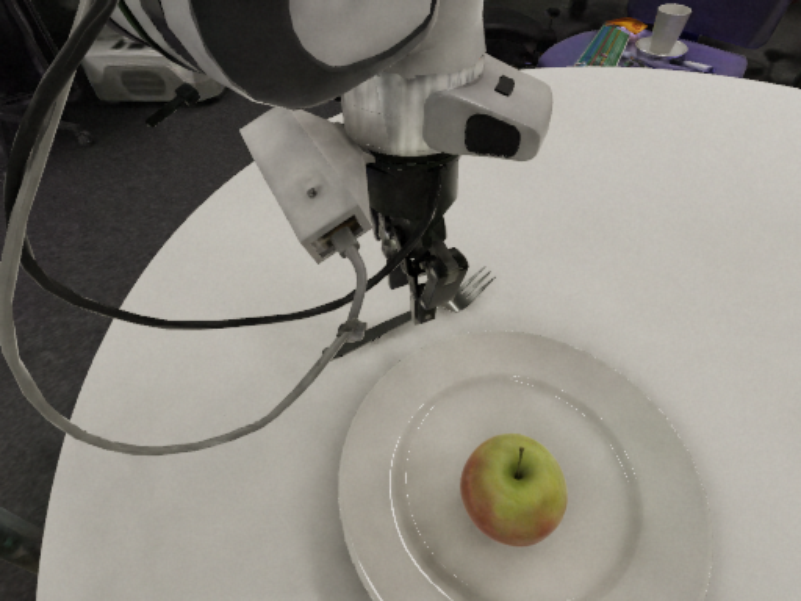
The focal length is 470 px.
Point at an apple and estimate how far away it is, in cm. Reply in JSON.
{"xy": [501, 495], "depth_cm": 27.9}
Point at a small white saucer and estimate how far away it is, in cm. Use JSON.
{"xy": [645, 49], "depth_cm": 140.2}
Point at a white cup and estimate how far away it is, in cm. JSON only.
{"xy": [667, 30], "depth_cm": 132.4}
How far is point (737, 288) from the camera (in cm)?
48.6
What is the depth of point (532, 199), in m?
0.601
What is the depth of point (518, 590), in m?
0.303
